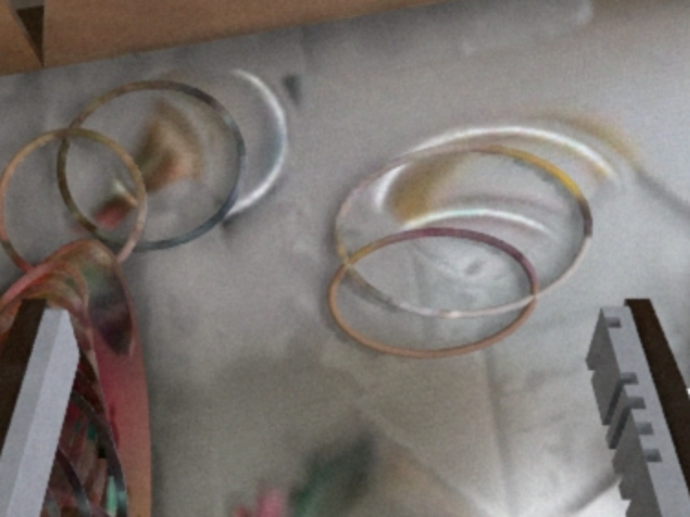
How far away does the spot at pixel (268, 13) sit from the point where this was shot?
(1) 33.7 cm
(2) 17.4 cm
(2) 17.4 cm
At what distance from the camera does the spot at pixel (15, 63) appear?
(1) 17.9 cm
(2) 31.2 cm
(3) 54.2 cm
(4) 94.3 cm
(1) 17.9 cm
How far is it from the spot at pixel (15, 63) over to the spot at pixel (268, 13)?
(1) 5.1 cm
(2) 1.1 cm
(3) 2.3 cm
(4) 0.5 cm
(1) 5.1 cm
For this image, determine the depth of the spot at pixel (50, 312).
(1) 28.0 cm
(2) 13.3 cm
(2) 13.3 cm
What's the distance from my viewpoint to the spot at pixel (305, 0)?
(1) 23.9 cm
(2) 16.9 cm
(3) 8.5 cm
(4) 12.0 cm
(2) 16.9 cm
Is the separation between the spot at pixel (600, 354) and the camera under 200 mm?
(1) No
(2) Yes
(2) Yes
